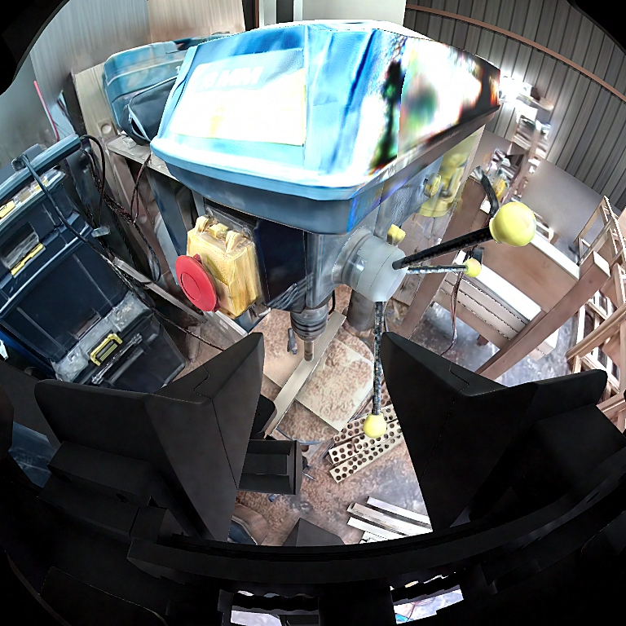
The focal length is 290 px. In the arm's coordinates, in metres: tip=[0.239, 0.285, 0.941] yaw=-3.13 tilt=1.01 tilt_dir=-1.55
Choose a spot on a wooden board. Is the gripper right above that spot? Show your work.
Wooden board: at (344, 383)
Where the gripper would land: (306, 469)
Gap right in the picture ≈ 0.068 m
Gap up in the picture ≈ 0.130 m
Picture right, in the arm's axes = (cos(yaw), sin(yaw)) = (cos(-3.13), sin(-3.13)) = (-1.000, -0.012)
Picture up, in the arm's axes = (-sin(yaw), cos(yaw)) = (0.012, -1.000)
Move = gap right × picture right + gap up × picture up = 0.068 × (-1.000, -0.012) + 0.130 × (0.012, -1.000) = (-0.066, -0.131) m
Target = tip + move = (0.239, 0.285) + (-0.066, -0.131) = (0.173, 0.154) m
Length of the move = √((-0.066)² + (-0.131)²) = 0.147 m
Lined up (within 0.02 m)? 0.147 ≥ 0.02, so no
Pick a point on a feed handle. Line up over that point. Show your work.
Feed handle: at (514, 218)
Where the gripper would land: (306, 469)
Gap right in the picture ≈ 0.103 m
Gap up in the picture ≈ 0.055 m
Picture right, in the arm's axes = (cos(yaw), sin(yaw)) = (cos(-3.13), sin(-3.13)) = (-1.000, -0.012)
Picture up, in the arm's axes = (-sin(yaw), cos(yaw)) = (0.012, -1.000)
Move = gap right × picture right + gap up × picture up = 0.103 × (-1.000, -0.012) + 0.055 × (0.012, -1.000) = (-0.102, -0.056) m
Target = tip + move = (0.239, 0.285) + (-0.102, -0.056) = (0.137, 0.229) m
Length of the move = √((-0.102)² + (-0.056)²) = 0.116 m
Lined up already (within 0.02 m)? 0.116 ≥ 0.02, so no
